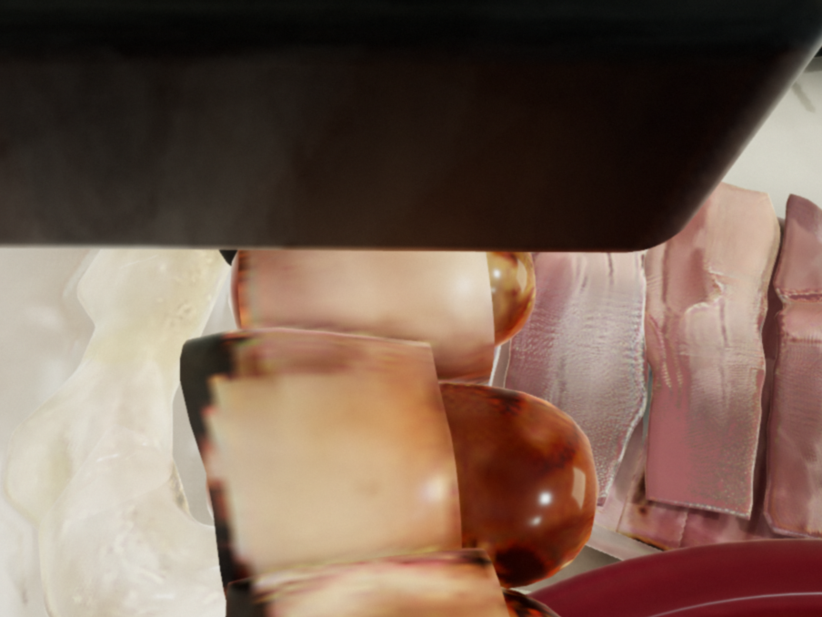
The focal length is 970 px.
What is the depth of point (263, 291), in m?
0.140
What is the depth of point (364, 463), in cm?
12.0
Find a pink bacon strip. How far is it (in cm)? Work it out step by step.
Location: (700, 286)
Opposite edges: (645, 341), (763, 353)
Size in pixels = √((763 − 645)² + (353 − 341)²) = 119 px
Actual size ≈ 3.9 cm
Depth = focal length × actual size / size in pixels = 970 × 3.9 / 119 = 31.8 cm
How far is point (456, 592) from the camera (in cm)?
11.1
